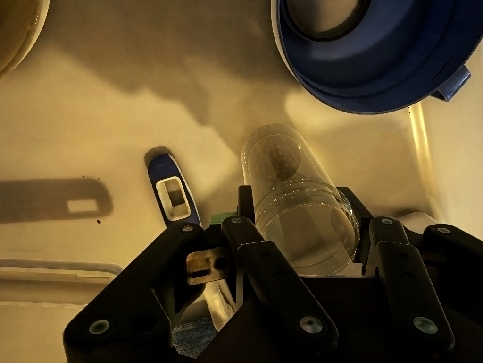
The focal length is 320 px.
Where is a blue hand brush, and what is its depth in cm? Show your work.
Pixel: (165, 161)
Opposite edges: (156, 199), (188, 187)
Apparent size = √((188 − 156)² + (199 − 187)²) = 34 px
Real size ≈ 2.3 cm
Depth = focal length × real size / apparent size = 320 × 2.3 / 34 = 21.6 cm
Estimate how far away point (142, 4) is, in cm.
18.9
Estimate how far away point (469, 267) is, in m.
0.115
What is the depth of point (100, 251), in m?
0.261
